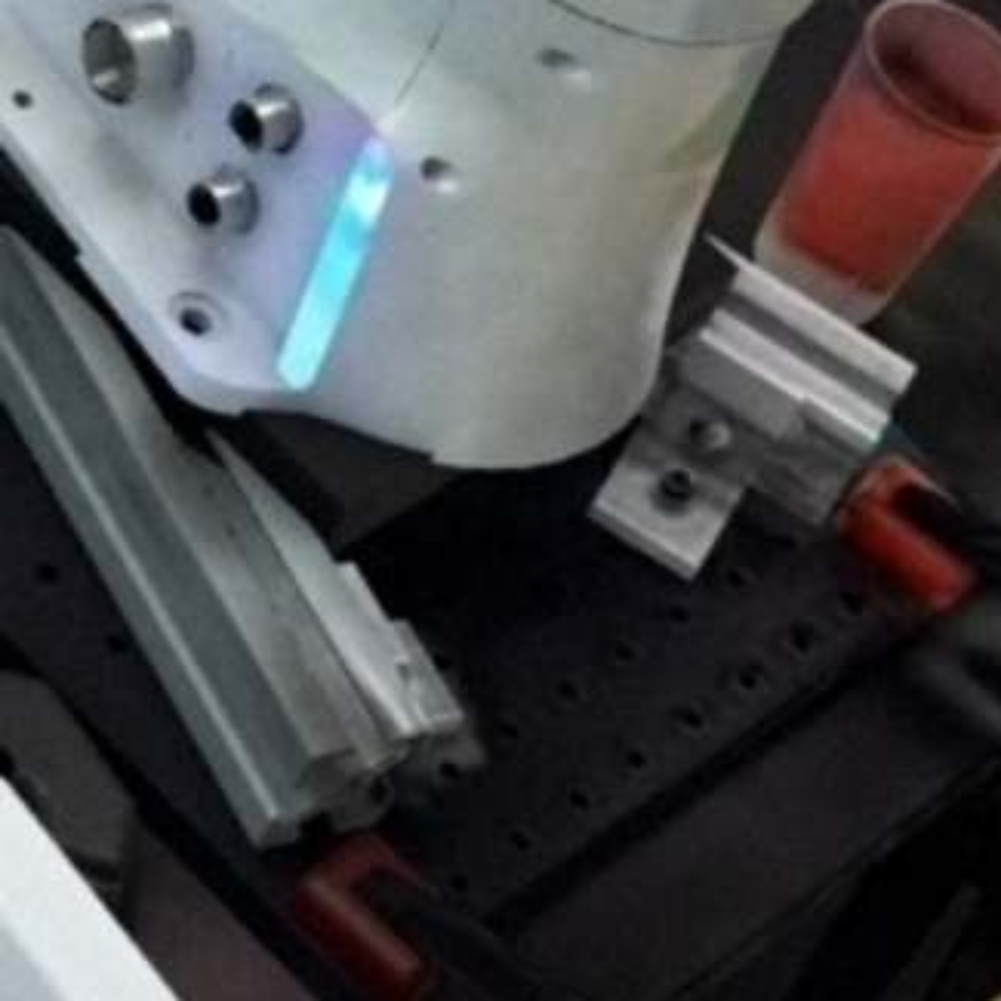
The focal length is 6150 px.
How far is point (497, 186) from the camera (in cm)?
151.5
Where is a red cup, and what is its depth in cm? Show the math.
Position in the image: (873, 146)
Edge pixels: (822, 114), (964, 202)
Size in pixels = sqrt((964 - 822)^2 + (202 - 114)^2) = 167 px
True size: about 4.8 cm
Depth = focal length * true size / size in pixels = 6150 * 4.8 / 167 = 176.8 cm
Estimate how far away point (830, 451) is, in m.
1.675
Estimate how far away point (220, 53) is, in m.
1.539
